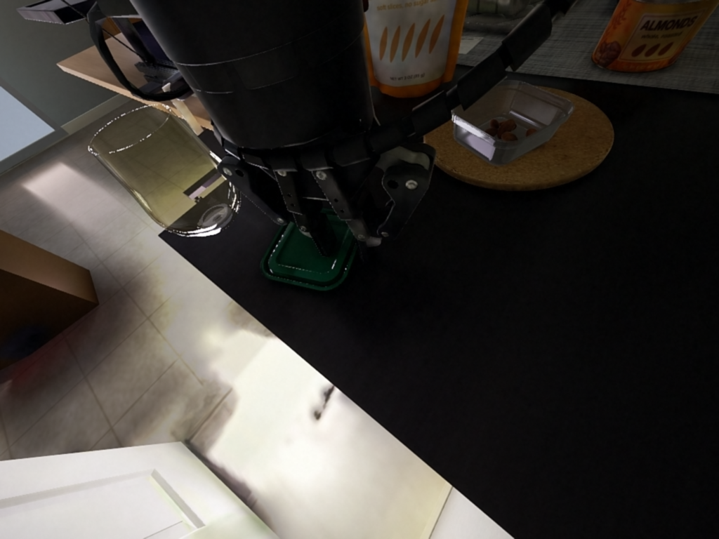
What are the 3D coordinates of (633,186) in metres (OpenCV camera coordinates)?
(0.242, -0.073, 0.216)

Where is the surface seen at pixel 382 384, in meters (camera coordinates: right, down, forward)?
(0.016, 0.080, 0.170)

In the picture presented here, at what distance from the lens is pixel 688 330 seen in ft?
0.511

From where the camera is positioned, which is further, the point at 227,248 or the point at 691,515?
the point at 227,248

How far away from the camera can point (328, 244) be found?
0.220 metres

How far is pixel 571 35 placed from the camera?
364 millimetres

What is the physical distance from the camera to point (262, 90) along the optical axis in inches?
3.26

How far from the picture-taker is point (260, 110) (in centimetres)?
8.8

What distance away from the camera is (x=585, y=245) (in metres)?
0.196

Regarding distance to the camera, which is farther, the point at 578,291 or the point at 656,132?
the point at 656,132

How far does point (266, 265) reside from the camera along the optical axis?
239 millimetres

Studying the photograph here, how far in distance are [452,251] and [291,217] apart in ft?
0.454

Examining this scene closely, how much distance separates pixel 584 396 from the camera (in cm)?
14.8

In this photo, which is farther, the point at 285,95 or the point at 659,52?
the point at 659,52

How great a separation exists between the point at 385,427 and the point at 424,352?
0.178 ft

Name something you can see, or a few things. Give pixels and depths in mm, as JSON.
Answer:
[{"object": "clear glass jar", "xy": [143, 145], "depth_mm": 184}]

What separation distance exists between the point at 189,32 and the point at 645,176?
0.339m

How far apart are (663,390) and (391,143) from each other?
0.686 ft
